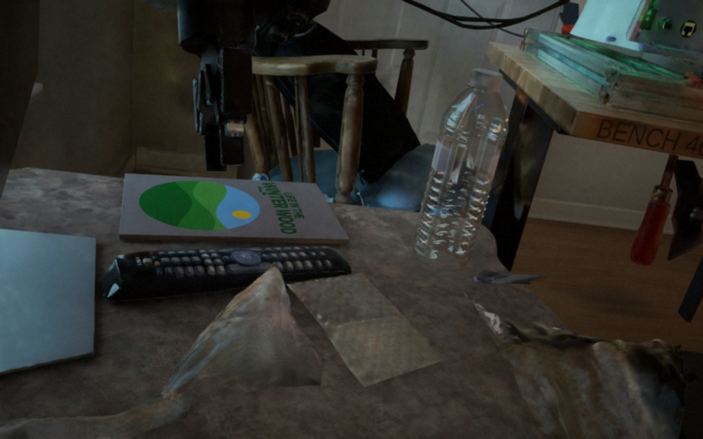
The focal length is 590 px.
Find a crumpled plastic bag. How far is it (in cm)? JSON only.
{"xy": [636, 378], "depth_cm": 42.2}
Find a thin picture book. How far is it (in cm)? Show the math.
Location: (244, 206)
Endpoints: (122, 206), (332, 210)
Span in pixels = √((332 − 122)² + (210 − 206)²) = 210 px
Actual span ≈ 22.6 cm
Distance = focal length × actual span ÷ span in pixels = 590 × 22.6 ÷ 210 = 63.5 cm
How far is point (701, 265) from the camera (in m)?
0.662
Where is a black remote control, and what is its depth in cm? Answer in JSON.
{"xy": [128, 279], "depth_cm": 46.3}
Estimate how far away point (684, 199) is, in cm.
64.8
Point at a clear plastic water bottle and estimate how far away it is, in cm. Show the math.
Location: (472, 133)
Endpoints: (438, 270), (483, 91)
Span in pixels = √((483 − 438)² + (270 − 91)²) = 185 px
Actual span ≈ 18.1 cm
Distance = focal length × actual span ÷ span in pixels = 590 × 18.1 ÷ 185 = 57.7 cm
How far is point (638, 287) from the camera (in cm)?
192.4
